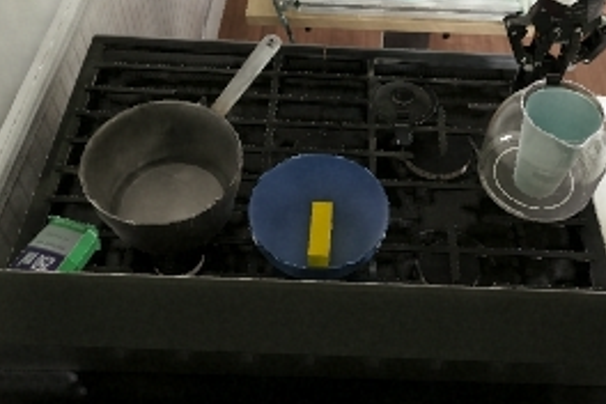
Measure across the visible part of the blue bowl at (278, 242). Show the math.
Physical size ≈ 17.3 cm
Edge pixels: (248, 216), (390, 216)
Size in pixels = 390 − 248 = 142 px
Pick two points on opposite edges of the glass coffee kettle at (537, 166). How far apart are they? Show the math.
Physical size ≈ 17.6 cm
Edge pixels: (513, 213), (580, 85)
Size in pixels = √((580 − 513)² + (213 − 85)²) = 144 px
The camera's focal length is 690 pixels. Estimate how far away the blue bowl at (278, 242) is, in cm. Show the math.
Distance from the camera = focal length × physical size ÷ size in pixels = 690 × 17.3 ÷ 142 = 84.1 cm
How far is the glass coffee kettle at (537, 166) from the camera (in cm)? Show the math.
Distance from the camera = focal length × physical size ÷ size in pixels = 690 × 17.6 ÷ 144 = 84.3 cm
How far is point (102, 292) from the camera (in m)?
0.551
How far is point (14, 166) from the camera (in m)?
1.004
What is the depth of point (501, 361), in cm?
53.0
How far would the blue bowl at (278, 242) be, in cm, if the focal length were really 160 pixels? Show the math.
Distance from the camera = focal length × physical size ÷ size in pixels = 160 × 17.3 ÷ 142 = 19.5 cm
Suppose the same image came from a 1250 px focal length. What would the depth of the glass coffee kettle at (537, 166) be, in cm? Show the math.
Distance from the camera = focal length × physical size ÷ size in pixels = 1250 × 17.6 ÷ 144 = 152.8 cm
